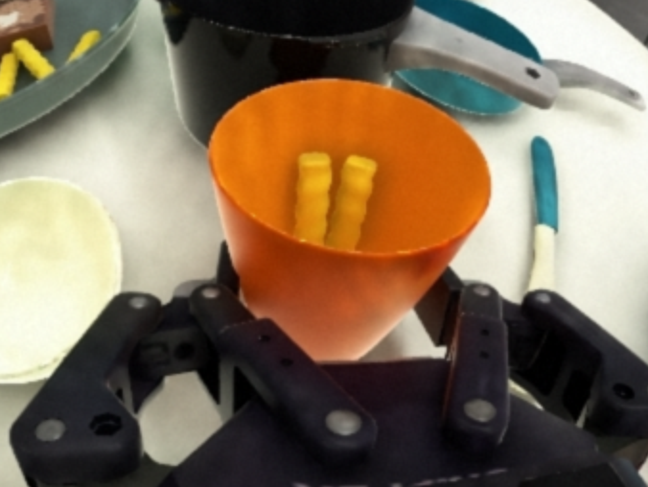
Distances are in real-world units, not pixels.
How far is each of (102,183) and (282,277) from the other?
0.138 m

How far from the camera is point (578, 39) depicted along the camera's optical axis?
369 mm

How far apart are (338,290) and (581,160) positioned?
0.235m

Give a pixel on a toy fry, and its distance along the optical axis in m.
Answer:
(305, 206), 0.166 m

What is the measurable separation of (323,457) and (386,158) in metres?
0.116

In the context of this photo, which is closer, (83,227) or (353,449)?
(353,449)

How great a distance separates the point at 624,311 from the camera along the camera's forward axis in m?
0.208

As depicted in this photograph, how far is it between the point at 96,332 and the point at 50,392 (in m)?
0.022

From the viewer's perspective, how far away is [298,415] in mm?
75

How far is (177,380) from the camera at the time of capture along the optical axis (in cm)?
16.1

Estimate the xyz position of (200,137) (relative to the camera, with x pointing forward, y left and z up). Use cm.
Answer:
(20.8, 5.7, 5.0)

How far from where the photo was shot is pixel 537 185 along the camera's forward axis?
235 mm

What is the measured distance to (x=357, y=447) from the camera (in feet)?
0.229

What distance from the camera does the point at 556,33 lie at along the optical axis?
1.200ft

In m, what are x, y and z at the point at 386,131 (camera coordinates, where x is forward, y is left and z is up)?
(0.159, -0.022, 0.038)

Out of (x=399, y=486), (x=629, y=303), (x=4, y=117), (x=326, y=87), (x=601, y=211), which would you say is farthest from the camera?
(x=601, y=211)

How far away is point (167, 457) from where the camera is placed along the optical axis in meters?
0.145

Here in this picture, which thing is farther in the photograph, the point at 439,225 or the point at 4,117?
the point at 4,117
